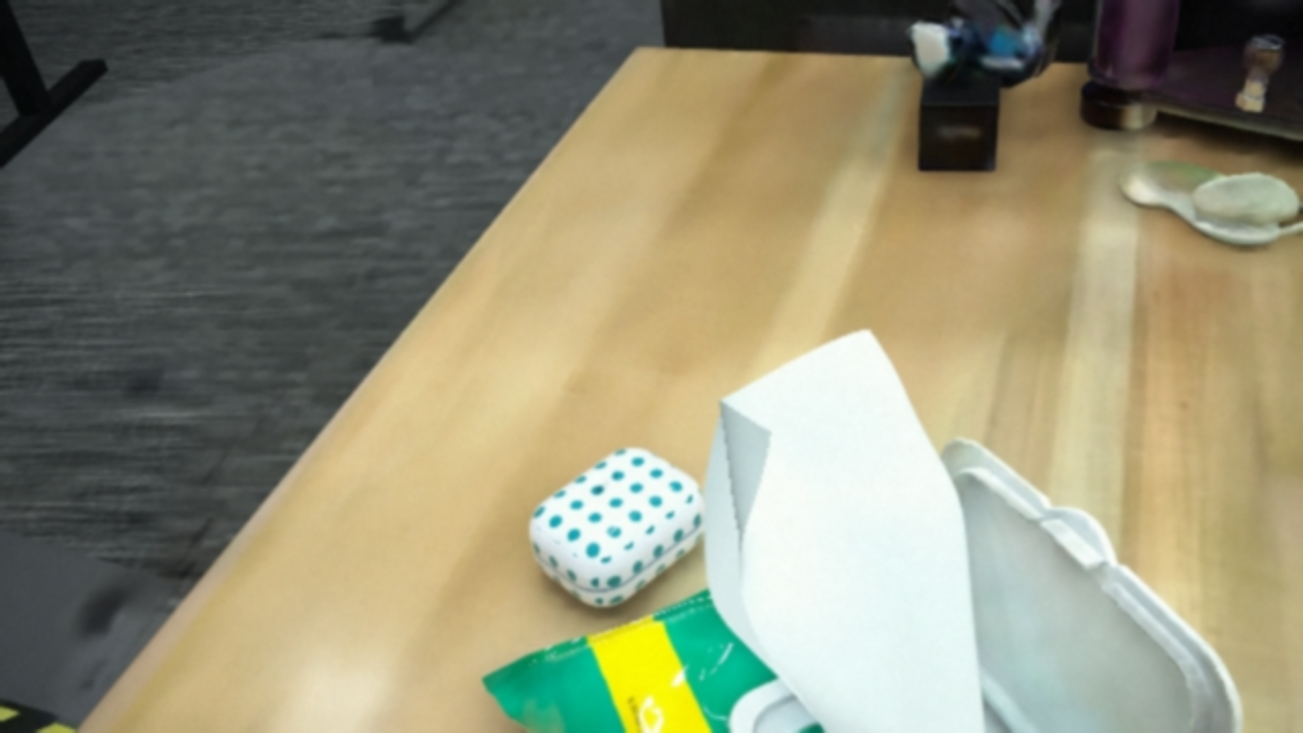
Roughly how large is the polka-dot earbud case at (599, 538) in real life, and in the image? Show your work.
Physical size ≈ 6.2 cm
Edge pixels: (551, 575), (686, 474)
Size in the image = √((686 - 551)² + (575 - 474)²) = 169 px
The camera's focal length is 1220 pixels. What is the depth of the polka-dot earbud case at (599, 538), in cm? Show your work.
Depth = focal length · physical size / size in the image = 1220 · 6.2 / 169 = 44.8 cm
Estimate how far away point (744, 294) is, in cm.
59.6
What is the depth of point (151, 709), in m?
0.43
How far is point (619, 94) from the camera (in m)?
0.79
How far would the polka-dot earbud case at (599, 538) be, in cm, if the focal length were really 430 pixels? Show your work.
Depth = focal length · physical size / size in the image = 430 · 6.2 / 169 = 15.8 cm
